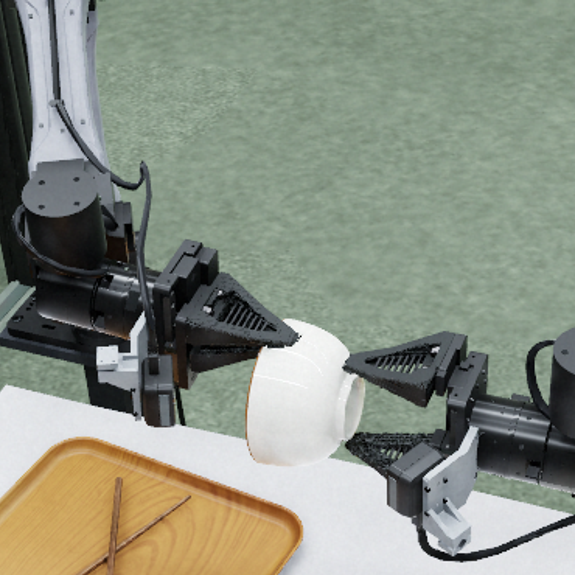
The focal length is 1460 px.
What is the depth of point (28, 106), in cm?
238.3
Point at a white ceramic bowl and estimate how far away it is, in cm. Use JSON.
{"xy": [282, 407], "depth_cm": 107.5}
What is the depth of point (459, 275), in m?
2.56
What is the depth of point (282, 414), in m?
1.08
